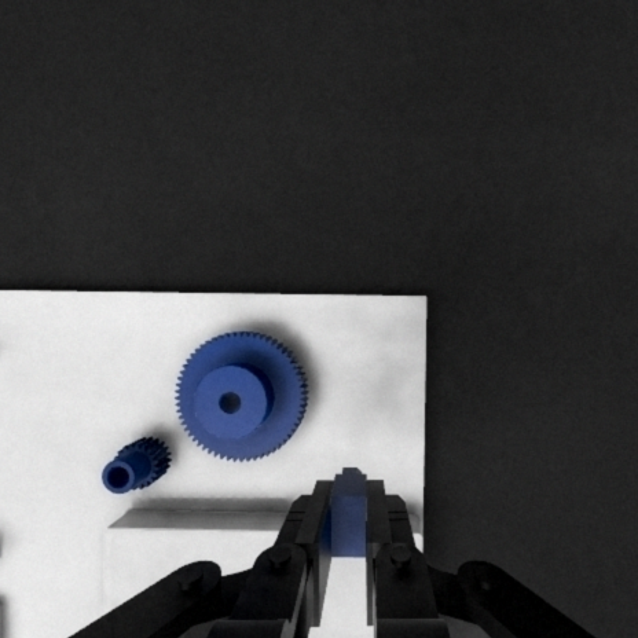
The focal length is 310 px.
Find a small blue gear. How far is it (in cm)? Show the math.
Pixel: (143, 470)
Edge pixels: (126, 445), (146, 486)
Apparent size = √((146 - 126)² + (486 - 445)²) = 46 px
True size ≈ 2.2 cm
Depth = focal length × true size / apparent size = 310 × 2.2 / 46 = 14.8 cm
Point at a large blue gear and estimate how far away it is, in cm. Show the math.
Pixel: (230, 371)
Edge pixels: (228, 460), (254, 332)
Apparent size = √((254 - 228)² + (460 - 332)²) = 131 px
True size ≈ 6.2 cm
Depth = focal length × true size / apparent size = 310 × 6.2 / 131 = 14.7 cm
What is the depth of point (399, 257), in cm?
16.5
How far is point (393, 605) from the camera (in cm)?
6.3
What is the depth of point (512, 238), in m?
0.164
